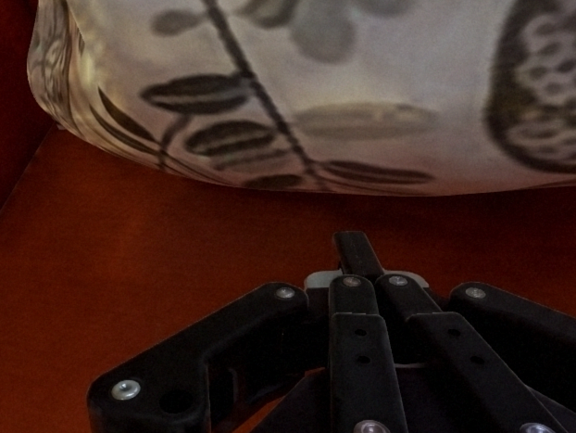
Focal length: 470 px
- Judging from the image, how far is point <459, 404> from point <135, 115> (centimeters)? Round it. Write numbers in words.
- sixteen centimetres
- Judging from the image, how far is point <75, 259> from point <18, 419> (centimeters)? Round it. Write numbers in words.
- nine centimetres
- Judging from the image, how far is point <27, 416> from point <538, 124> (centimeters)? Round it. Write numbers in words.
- twenty-six centimetres
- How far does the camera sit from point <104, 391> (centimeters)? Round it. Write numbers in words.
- eight centimetres
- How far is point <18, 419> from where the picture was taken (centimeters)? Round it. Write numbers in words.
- twenty-three centimetres
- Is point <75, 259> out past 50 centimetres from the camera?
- nope
